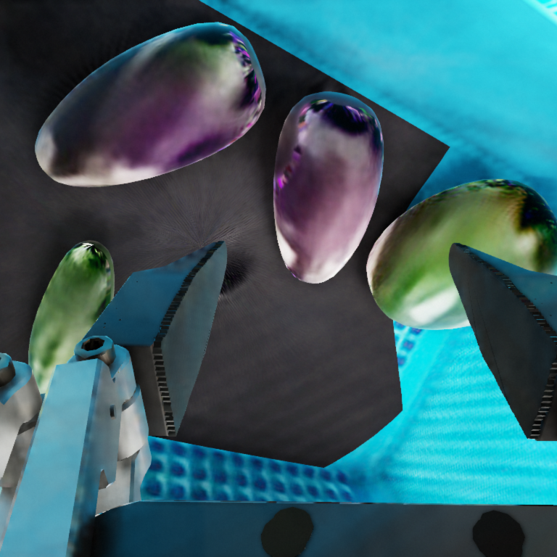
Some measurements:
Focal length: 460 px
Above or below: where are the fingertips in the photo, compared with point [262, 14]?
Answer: below
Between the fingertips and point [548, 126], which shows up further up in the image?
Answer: point [548, 126]
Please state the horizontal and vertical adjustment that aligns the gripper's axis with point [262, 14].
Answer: 2.5 cm to the left, 6.2 cm up
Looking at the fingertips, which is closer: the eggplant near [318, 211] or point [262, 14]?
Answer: eggplant near [318, 211]
